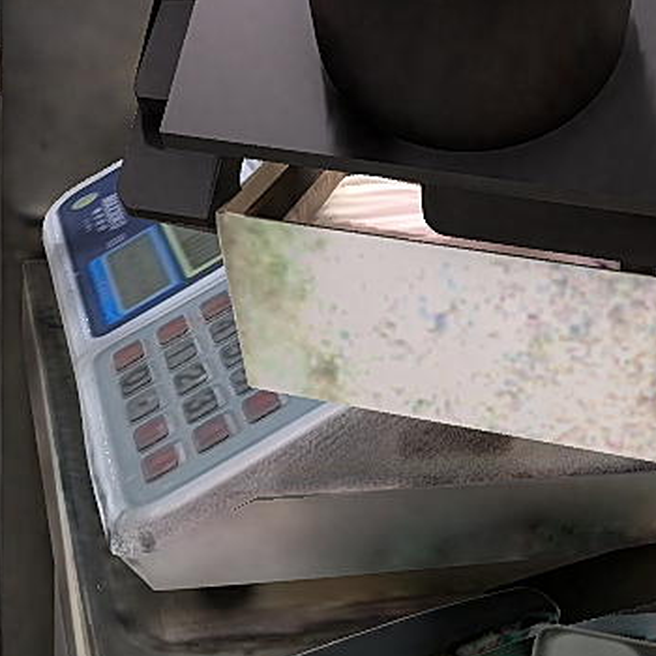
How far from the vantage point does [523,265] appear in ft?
0.882

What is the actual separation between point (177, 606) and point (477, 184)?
285 millimetres

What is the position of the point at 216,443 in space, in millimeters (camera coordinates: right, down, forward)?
(-37, 39, 464)

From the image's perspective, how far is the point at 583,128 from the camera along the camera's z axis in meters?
0.241

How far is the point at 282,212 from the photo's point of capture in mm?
299

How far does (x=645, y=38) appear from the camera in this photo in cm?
24.7

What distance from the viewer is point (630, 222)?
0.252 m

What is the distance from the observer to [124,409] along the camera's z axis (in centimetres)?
51.2

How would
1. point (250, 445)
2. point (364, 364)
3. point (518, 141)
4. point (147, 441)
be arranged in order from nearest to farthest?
point (518, 141)
point (364, 364)
point (250, 445)
point (147, 441)

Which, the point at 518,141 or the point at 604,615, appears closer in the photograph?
the point at 518,141

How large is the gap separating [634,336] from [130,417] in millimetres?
270

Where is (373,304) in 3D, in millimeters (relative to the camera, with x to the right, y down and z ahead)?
(9, -5, 281)

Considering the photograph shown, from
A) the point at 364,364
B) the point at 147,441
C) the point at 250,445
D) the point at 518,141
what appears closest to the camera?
the point at 518,141

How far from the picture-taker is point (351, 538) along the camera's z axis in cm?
48.0

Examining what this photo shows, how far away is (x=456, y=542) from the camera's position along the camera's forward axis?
0.495 meters

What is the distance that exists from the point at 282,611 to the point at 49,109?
37.9 cm

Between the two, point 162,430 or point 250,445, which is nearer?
point 250,445

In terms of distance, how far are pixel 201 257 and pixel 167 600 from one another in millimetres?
161

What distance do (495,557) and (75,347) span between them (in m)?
0.199

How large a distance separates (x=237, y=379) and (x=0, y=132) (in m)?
0.336

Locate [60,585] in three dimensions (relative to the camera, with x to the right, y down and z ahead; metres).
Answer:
(-0.109, 0.105, 0.564)

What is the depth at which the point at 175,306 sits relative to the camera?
56.4 centimetres
